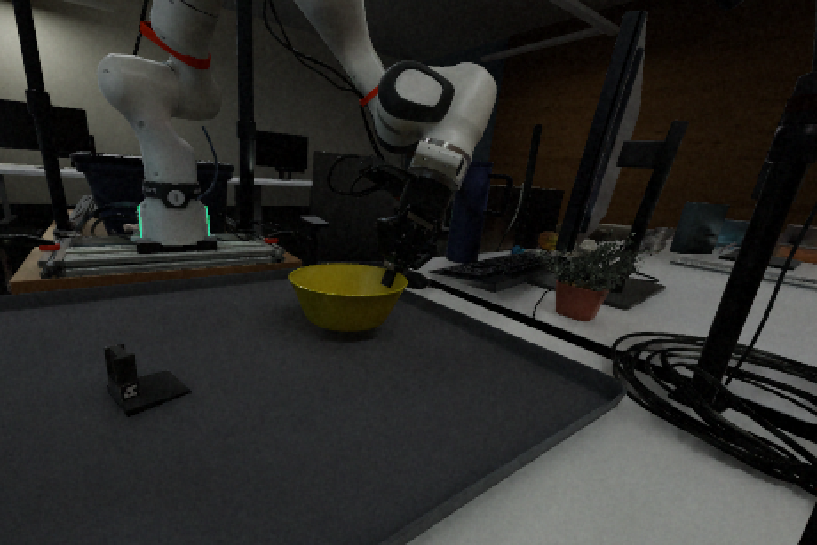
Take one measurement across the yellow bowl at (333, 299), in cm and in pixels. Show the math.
Actual span ≈ 14.0 cm
Edge pixels: (298, 297), (399, 297)
Span in the image = 399 − 298 = 101 px
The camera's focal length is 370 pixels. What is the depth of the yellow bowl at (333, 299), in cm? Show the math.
Distance = focal length × actual span ÷ span in the image = 370 × 14.0 ÷ 101 = 51.3 cm
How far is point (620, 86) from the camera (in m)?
0.54
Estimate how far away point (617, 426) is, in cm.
39.1
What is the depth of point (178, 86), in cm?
78.8
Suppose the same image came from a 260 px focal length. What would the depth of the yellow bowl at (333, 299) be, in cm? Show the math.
Distance = focal length × actual span ÷ span in the image = 260 × 14.0 ÷ 101 = 36.0 cm
